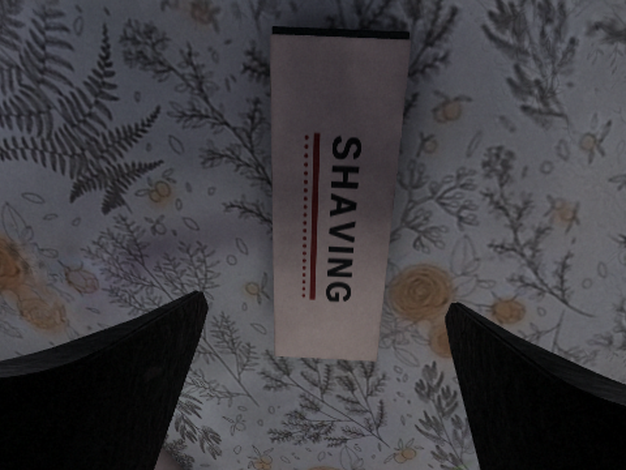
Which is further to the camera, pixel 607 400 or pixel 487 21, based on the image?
pixel 487 21

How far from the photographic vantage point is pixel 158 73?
200mm

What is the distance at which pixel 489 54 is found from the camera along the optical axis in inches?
7.33

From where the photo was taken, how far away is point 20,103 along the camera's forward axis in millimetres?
210

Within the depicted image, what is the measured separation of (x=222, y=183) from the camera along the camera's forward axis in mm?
219

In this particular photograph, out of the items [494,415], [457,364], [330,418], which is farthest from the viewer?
[330,418]

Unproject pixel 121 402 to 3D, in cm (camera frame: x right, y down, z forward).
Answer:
(-4.7, 4.1, 9.8)

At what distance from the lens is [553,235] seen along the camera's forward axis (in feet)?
0.716

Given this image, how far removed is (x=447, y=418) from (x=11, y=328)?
11.83 inches

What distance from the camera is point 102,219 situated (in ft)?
0.762

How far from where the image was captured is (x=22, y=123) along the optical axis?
0.214 meters

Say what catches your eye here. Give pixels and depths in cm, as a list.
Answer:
- shaving razor box [344,82]: 16.4 cm

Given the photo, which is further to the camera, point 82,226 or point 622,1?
point 82,226

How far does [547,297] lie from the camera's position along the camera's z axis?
0.233 m

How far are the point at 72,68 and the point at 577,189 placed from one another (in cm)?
26.9

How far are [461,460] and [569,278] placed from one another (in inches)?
6.25

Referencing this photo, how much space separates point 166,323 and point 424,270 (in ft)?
0.517

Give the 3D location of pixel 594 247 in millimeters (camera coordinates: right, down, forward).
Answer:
(161, 7, 219)
